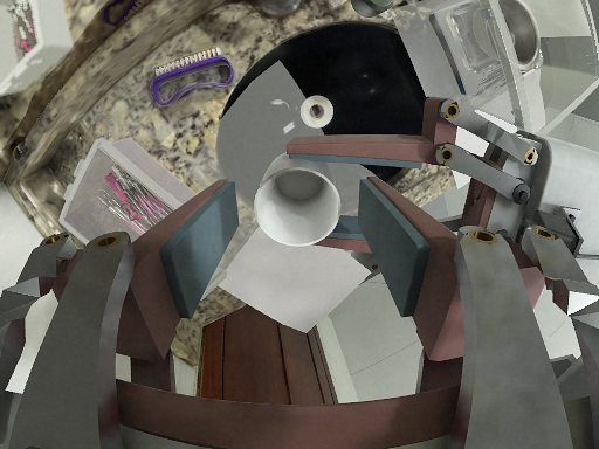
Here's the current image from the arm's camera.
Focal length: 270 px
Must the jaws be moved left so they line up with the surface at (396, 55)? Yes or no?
No
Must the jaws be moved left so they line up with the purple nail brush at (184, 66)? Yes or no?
Yes
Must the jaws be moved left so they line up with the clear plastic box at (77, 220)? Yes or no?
Yes
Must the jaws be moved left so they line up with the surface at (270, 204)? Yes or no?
Yes
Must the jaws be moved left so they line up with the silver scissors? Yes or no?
Yes
